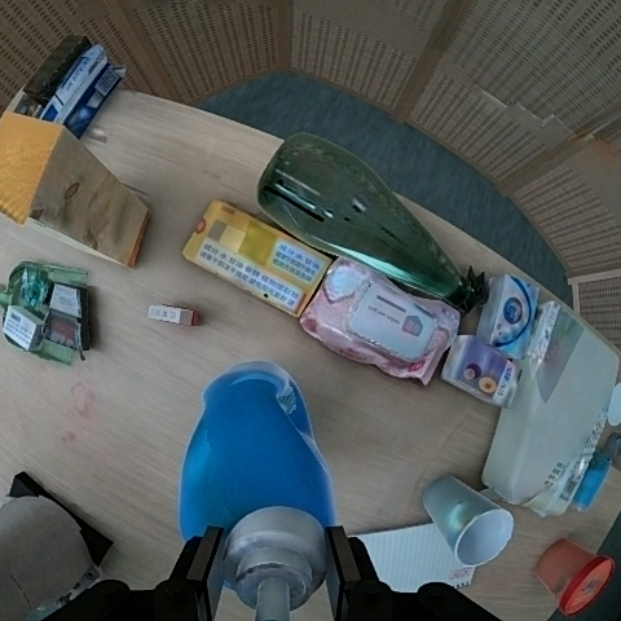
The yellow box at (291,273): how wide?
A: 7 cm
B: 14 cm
A: 7 cm

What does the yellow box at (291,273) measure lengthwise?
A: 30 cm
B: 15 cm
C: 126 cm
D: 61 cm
B: 15 cm

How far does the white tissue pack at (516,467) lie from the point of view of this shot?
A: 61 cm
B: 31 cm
B: 31 cm

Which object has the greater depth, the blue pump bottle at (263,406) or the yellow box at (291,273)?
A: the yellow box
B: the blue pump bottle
A: the yellow box

